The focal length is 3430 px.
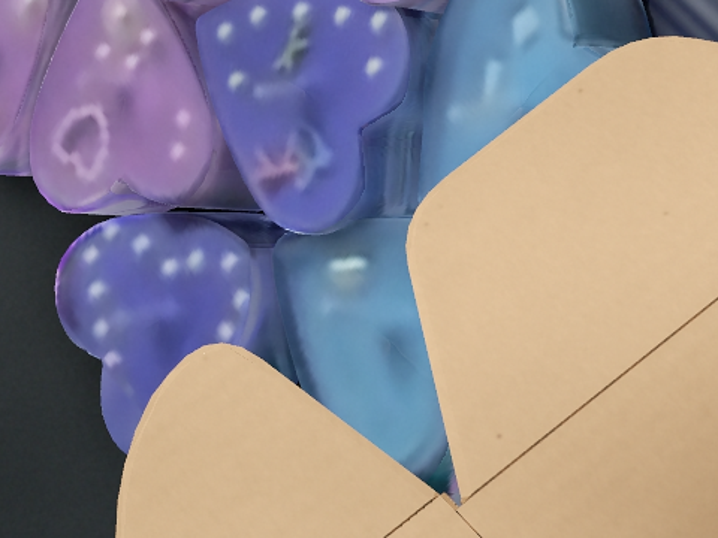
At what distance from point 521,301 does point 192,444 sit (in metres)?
0.044

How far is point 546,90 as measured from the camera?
1.621ft

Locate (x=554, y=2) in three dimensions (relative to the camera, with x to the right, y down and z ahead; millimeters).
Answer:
(28, -38, 493)

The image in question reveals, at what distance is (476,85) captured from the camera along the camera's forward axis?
19.75 inches

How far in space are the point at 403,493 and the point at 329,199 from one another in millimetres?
111

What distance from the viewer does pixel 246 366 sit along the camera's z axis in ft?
1.386

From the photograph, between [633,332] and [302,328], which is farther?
[302,328]

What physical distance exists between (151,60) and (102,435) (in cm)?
7.1

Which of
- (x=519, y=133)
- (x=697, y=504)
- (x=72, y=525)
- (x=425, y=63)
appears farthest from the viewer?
(x=72, y=525)

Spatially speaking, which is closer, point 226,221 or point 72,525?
point 226,221

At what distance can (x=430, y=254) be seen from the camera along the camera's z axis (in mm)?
431

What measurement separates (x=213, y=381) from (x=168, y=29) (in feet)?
0.413

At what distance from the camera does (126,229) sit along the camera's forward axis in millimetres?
544

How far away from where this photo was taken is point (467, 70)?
1.649 ft

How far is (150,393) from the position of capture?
0.541 metres

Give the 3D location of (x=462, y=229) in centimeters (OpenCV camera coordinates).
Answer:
(1.3, -0.5, 43.2)

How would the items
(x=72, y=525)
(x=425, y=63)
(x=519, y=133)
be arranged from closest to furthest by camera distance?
(x=519, y=133) → (x=425, y=63) → (x=72, y=525)

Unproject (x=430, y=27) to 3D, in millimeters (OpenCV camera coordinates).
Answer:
(11, -36, 512)

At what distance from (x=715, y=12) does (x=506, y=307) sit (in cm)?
9.3

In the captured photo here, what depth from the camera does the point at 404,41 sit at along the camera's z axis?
19.95 inches

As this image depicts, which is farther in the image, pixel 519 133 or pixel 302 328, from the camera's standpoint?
pixel 302 328

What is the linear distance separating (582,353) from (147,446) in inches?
2.14

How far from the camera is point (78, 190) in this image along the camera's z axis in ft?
1.797
